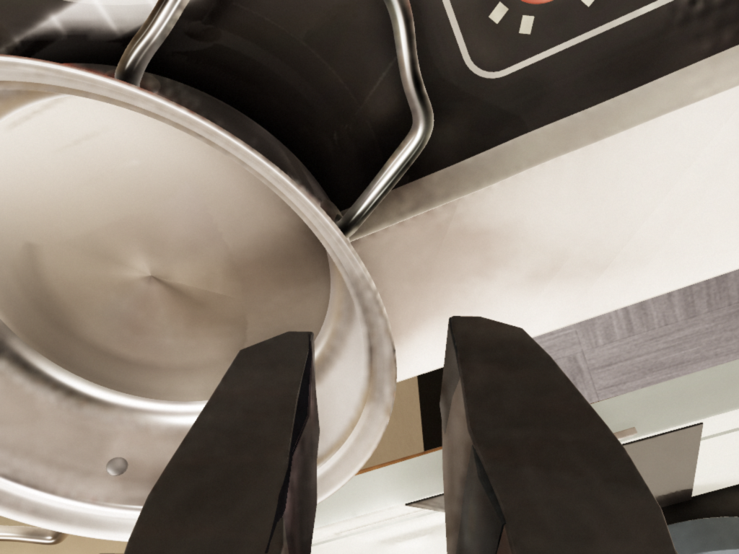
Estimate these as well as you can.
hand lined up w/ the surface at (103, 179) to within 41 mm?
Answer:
no
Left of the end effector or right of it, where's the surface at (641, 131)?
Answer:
Right!
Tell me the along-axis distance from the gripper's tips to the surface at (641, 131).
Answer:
Estimated 3 cm.
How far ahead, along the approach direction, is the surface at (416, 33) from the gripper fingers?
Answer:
About 3 cm along the axis.
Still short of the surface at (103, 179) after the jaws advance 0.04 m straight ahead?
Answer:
no
